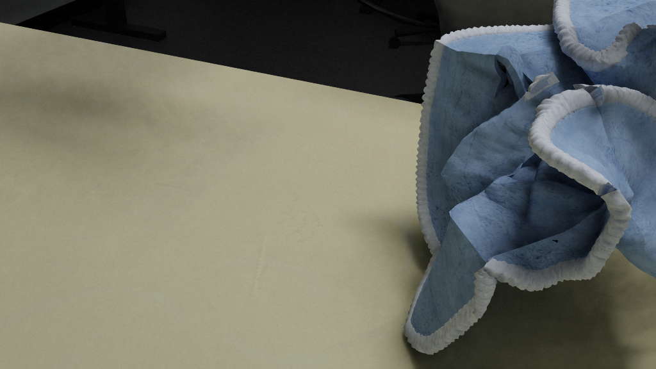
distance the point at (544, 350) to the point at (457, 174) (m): 0.12
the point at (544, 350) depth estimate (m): 0.34
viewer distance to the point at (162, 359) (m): 0.32
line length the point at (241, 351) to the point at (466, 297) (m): 0.13
